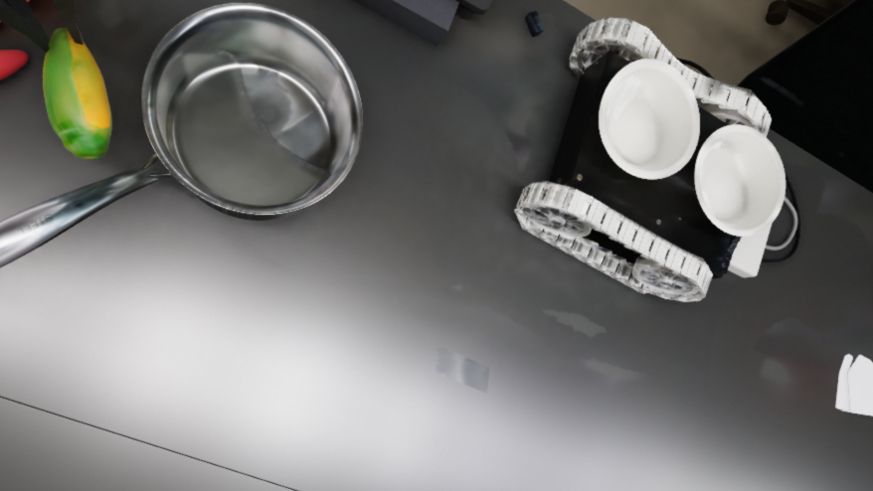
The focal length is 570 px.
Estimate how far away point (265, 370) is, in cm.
56.6
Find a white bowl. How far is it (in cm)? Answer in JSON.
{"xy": [641, 97], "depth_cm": 60.7}
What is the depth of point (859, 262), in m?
0.795
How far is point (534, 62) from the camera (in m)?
0.660
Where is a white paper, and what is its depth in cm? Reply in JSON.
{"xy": [871, 386], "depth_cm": 79.2}
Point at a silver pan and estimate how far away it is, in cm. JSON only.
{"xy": [218, 119], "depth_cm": 55.7}
